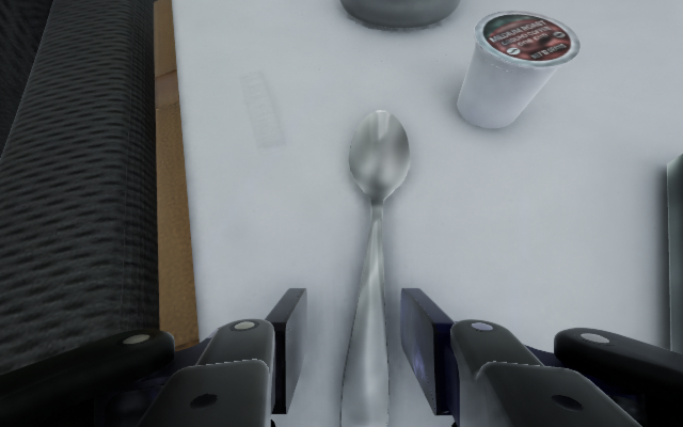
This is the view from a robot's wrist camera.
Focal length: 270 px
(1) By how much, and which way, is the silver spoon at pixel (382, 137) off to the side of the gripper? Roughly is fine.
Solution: 0.02 m to the right.
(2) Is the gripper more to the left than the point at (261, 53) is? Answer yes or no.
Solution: No.
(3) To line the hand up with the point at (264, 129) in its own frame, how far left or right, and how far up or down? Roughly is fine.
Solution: 0.05 m to the left, then 0.09 m up.
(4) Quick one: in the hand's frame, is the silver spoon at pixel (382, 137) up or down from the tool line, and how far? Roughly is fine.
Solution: 0.08 m up.
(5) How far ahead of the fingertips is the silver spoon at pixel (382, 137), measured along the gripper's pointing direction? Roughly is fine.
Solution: Approximately 0.06 m.
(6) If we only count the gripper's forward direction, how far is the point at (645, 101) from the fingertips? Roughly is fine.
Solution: Approximately 0.07 m.
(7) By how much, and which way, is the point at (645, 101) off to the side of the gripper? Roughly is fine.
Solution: 0.19 m to the right.
